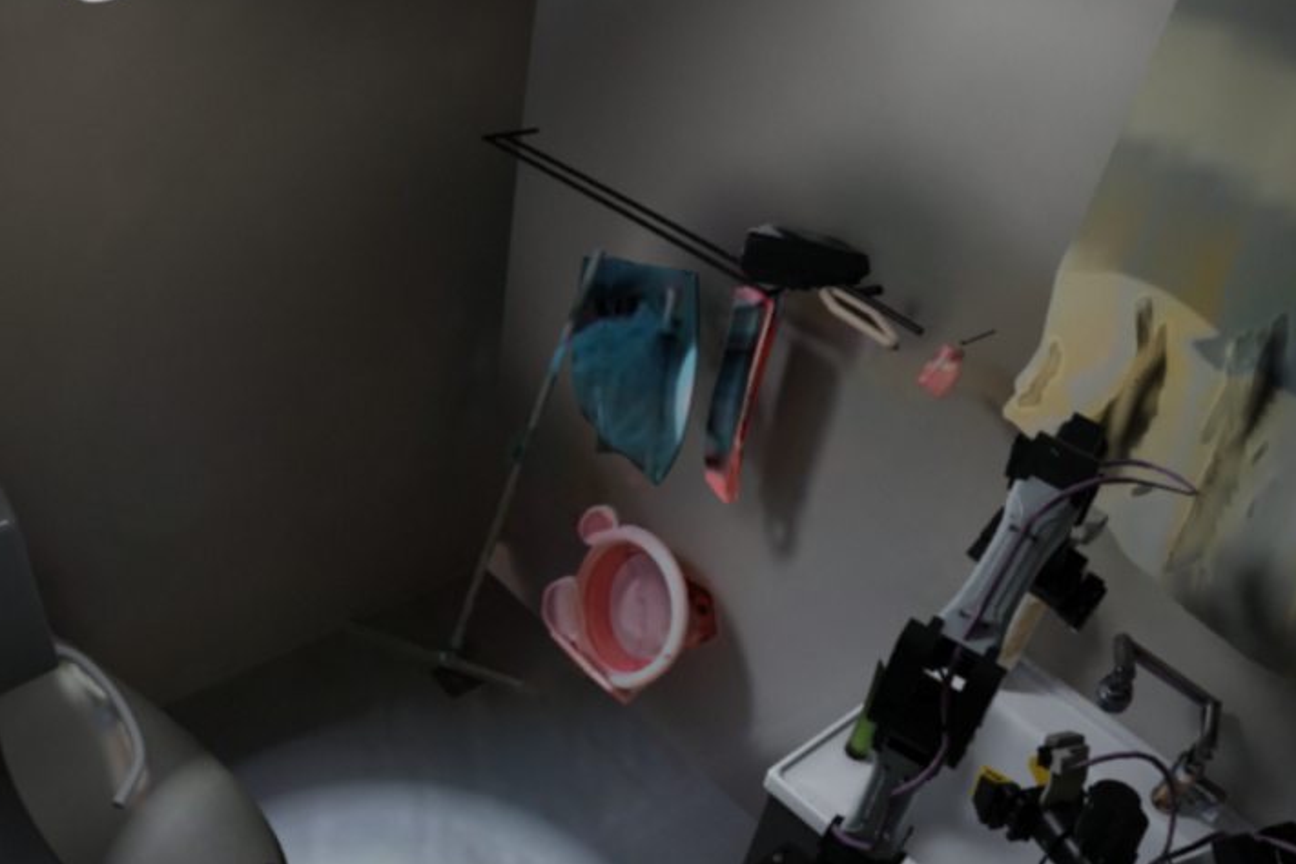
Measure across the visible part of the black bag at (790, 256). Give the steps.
Physical size: about 19.4 cm
Edge pixels: (742, 248), (869, 270)
Size in pixels = sqrt((869 - 742)^2 + (270 - 248)^2) = 129 px
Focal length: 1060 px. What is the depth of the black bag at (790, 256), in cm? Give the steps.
Distance from the camera = focal length * physical size / size in pixels = 1060 * 19.4 / 129 = 159.4 cm
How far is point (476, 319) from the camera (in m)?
2.211
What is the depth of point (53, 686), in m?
1.652
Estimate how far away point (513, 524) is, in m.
2.514
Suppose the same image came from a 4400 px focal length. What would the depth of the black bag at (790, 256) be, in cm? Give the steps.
Distance from the camera = focal length * physical size / size in pixels = 4400 * 19.4 / 129 = 661.7 cm
